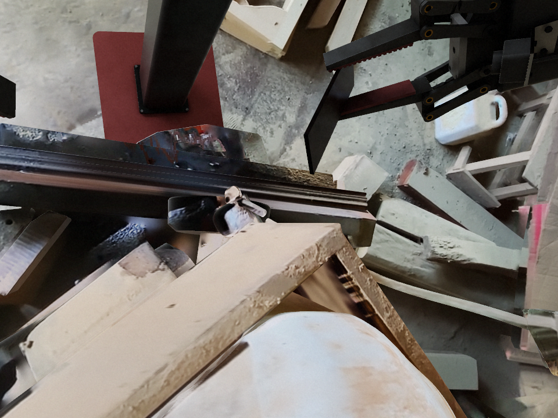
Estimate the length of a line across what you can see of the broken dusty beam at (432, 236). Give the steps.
True span ≈ 68.5 cm
Endpoints: (373, 211), (512, 271)
Span in pixels = √((512 - 373)² + (271 - 211)²) = 151 px
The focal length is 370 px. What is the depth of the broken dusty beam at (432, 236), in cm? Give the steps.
Depth = focal length × true span / span in pixels = 370 × 68.5 / 151 = 167.8 cm
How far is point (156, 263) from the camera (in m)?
0.313
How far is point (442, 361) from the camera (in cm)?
169.3
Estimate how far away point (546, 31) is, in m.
0.279
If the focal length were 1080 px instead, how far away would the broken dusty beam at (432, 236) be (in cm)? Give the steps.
Depth = focal length × true span / span in pixels = 1080 × 68.5 / 151 = 489.9 cm
